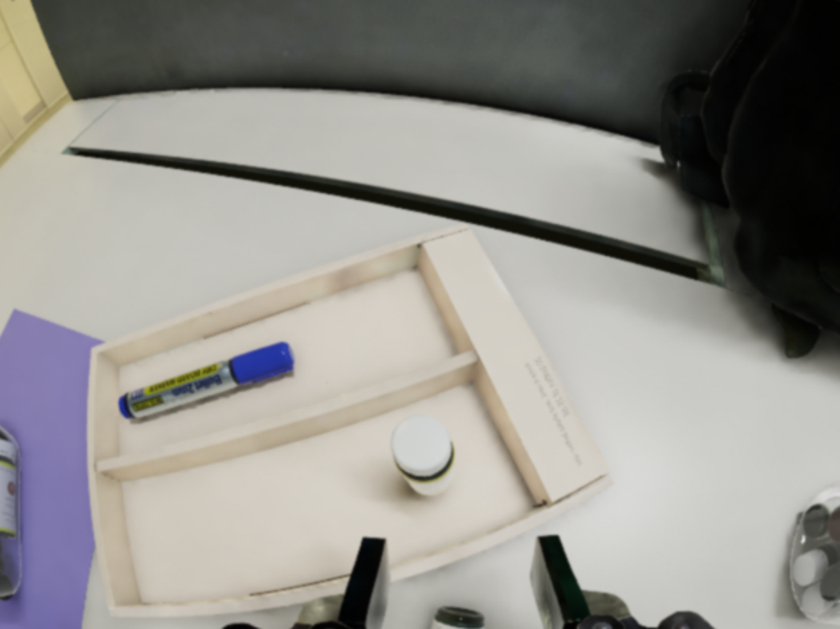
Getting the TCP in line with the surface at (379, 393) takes 39 millimeters to the left and 24 millimeters up.
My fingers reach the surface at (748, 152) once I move 204 millimeters to the right, 168 millimeters up and 120 millimeters forward.
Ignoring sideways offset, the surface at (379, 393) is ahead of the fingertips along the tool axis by 91 millimeters.
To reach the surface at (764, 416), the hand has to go right.
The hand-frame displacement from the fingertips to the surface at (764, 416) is 210 millimeters to the right, 11 millimeters down and 91 millimeters forward.
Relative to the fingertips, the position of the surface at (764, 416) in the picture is higher.
